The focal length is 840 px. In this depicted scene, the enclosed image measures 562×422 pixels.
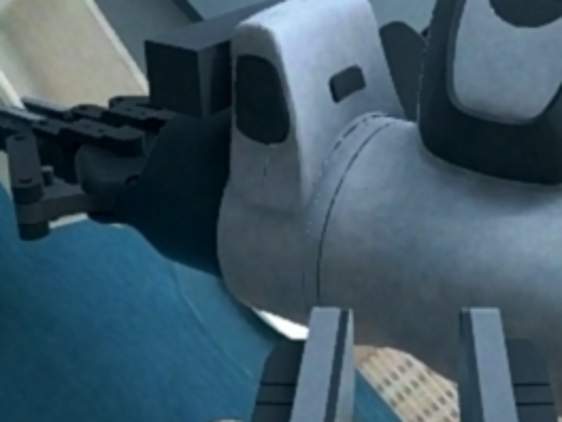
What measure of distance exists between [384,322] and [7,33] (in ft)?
1.193

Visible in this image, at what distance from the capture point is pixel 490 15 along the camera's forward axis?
0.267m

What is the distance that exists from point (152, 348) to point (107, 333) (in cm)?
4.9

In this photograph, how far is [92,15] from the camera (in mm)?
549

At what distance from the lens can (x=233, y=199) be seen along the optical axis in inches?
12.48

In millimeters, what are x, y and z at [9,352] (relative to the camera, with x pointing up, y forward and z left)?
(-86, 578, 167)

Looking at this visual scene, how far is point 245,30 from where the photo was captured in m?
0.291

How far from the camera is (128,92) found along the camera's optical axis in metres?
0.550

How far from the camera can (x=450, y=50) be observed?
0.888 feet

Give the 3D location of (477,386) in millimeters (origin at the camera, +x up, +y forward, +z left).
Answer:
(-27, 132, -31)

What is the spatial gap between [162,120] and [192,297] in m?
0.472

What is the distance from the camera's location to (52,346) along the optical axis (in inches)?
24.32

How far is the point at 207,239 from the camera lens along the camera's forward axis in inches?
13.26

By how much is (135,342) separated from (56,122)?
0.324m

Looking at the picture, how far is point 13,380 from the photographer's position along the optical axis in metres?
0.563

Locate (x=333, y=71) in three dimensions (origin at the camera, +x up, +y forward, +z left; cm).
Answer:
(5.1, 30.6, -1.9)
